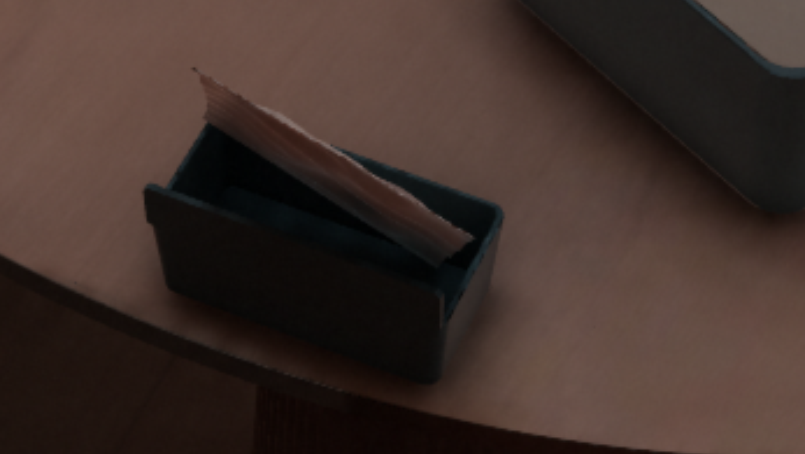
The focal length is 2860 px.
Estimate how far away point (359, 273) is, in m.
0.922
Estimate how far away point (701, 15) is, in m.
0.936
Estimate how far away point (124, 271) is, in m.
0.990
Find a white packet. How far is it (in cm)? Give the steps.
Position in the image: (298, 145)
Opposite edges: (205, 91), (455, 251)
Span in pixels = √((455 − 205)² + (251 − 91)²) = 297 px
Actual span ≈ 9.7 cm
Depth = focal length × actual span / span in pixels = 2860 × 9.7 / 297 = 93.4 cm
